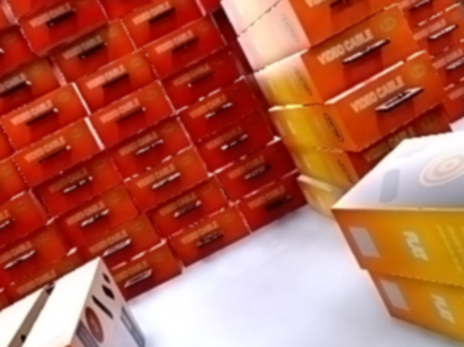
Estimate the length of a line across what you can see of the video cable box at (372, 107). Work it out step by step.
Physical size ≈ 17.4 cm
Endpoints: (283, 141), (441, 81)
Size in pixels = √((441 - 283)² + (141 - 81)²) = 169 px
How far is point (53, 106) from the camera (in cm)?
49.2
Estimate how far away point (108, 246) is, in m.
0.51
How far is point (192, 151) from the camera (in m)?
0.51
